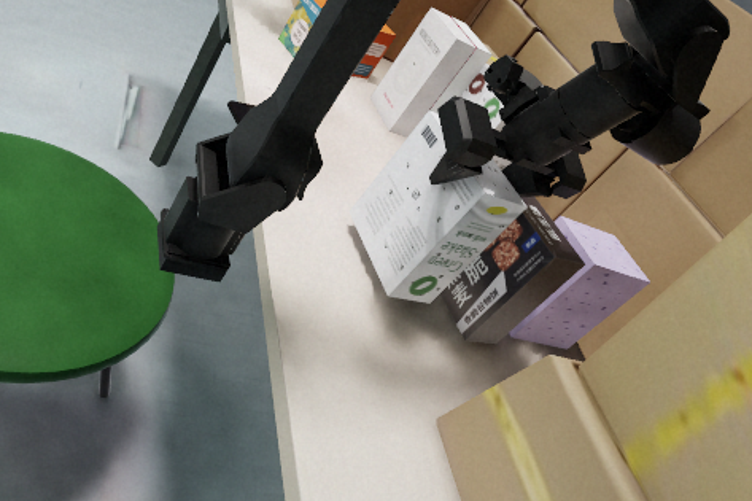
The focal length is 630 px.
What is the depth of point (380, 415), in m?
0.591
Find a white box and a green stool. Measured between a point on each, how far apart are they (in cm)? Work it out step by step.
White box: pixel (430, 221), depth ≈ 66.8 cm
Green stool: pixel (15, 306), depth ≈ 85.4 cm
Gap across the image ≈ 53.6 cm
Depth gap = 85.4 - 66.8 = 18.6 cm
Distance = √(gap across the image² + depth gap²) = √(53.6² + 18.6²) = 56.7 cm
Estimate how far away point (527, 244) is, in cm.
69.7
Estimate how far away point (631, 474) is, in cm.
46.4
